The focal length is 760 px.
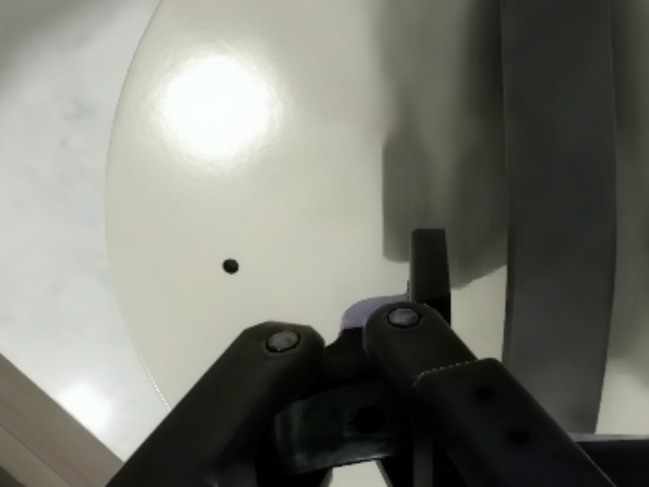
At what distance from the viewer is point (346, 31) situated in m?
0.158

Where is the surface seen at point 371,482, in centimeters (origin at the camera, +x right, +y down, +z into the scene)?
(1.3, 6.1, 20.2)

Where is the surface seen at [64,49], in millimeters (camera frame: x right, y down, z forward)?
(-94, -72, 287)

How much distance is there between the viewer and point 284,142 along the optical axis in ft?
0.555

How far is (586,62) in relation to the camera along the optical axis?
0.140 m

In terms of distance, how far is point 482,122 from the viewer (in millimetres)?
161

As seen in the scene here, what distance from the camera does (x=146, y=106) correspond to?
0.170 metres

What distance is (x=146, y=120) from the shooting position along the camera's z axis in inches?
6.76

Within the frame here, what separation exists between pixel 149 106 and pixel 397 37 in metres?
0.056

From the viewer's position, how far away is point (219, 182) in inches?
6.89

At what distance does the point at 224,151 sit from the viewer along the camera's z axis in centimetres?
17.2

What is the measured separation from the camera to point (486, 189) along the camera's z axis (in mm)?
167

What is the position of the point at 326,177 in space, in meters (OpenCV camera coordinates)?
(0.001, -0.015, 0.171)

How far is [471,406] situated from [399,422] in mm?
32

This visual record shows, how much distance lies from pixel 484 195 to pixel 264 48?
0.058m
